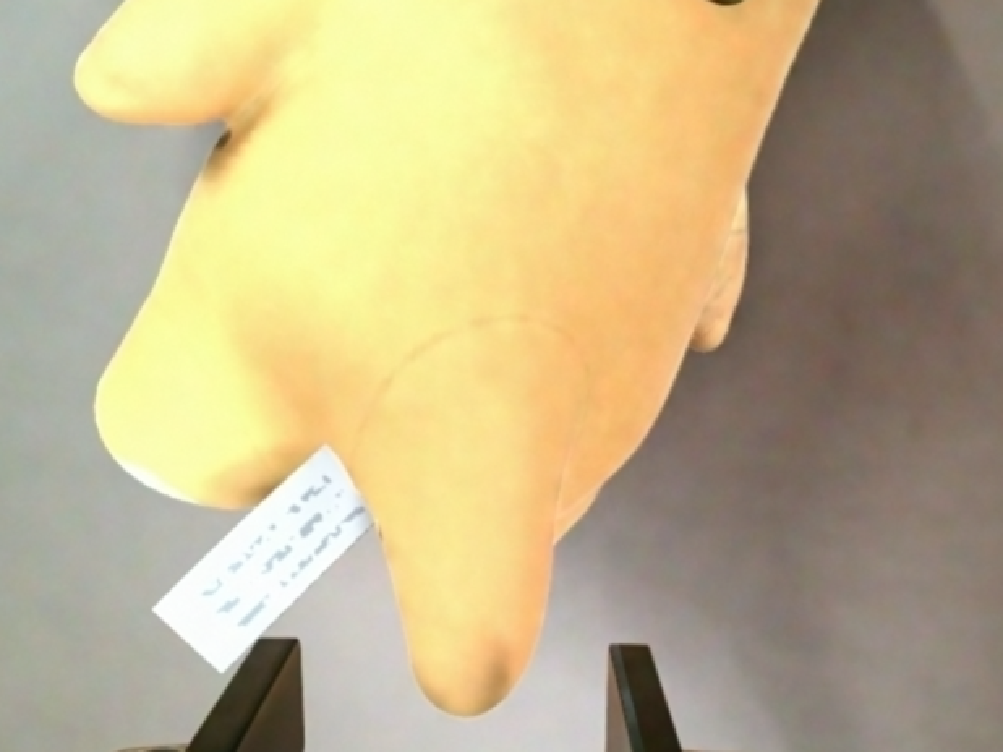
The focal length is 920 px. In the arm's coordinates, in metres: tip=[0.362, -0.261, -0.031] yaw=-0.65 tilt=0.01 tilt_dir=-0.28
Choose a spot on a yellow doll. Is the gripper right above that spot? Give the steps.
Yellow doll: pixel (426, 169)
Spot straight below the gripper: (460, 653)
Offset right in the picture: about -0.008 m
Offset up in the picture: about 0.090 m
Picture right, in the arm's axes = (cos(yaw), sin(yaw)) = (cos(-0.65), sin(-0.65)) = (0.796, -0.605)
Picture up, in the arm's axes = (-sin(yaw), cos(yaw)) = (0.605, 0.796)
Move = offset right * picture right + offset up * picture up = -0.008 * (0.796, -0.605) + 0.090 * (0.605, 0.796) = (0.048, 0.076) m
Goal = tip + move = (0.362, -0.261) + (0.048, 0.076) = (0.410, -0.185) m
Distance to move = sqrt(0.048^2 + 0.076^2) = 0.090 m
Lined up (within 0.02 m)? 0.090 >= 0.02, so no
